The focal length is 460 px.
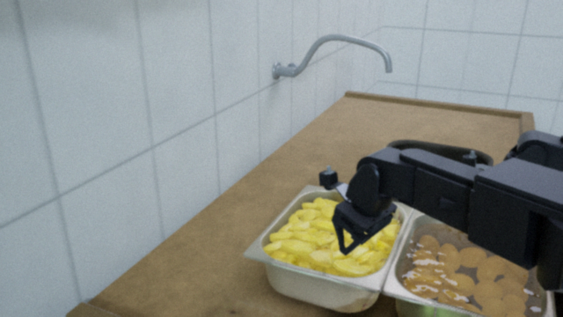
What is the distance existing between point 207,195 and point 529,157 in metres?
0.769

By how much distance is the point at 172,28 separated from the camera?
99.3cm

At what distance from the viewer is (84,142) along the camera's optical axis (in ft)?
2.701

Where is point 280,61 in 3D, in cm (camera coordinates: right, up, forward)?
(-0.4, 31.9, 151.8)

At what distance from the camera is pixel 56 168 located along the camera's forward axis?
0.779 metres

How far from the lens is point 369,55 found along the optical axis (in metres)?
2.569

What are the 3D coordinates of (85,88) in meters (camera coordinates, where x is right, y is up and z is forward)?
(-0.341, 0.122, 0.806)

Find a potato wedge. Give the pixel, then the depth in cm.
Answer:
(339, 264), 85.3 cm

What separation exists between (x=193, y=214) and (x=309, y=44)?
33.22 inches

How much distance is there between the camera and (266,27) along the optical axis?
138.6 centimetres

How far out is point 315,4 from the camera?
1.714 metres

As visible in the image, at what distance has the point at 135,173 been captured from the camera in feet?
3.164

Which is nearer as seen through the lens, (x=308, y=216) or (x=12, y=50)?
(x=12, y=50)

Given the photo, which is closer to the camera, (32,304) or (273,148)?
(32,304)

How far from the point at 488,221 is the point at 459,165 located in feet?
0.348

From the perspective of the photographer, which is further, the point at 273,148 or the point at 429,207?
the point at 273,148

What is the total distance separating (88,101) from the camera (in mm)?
817

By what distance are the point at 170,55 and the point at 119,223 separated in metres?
0.369
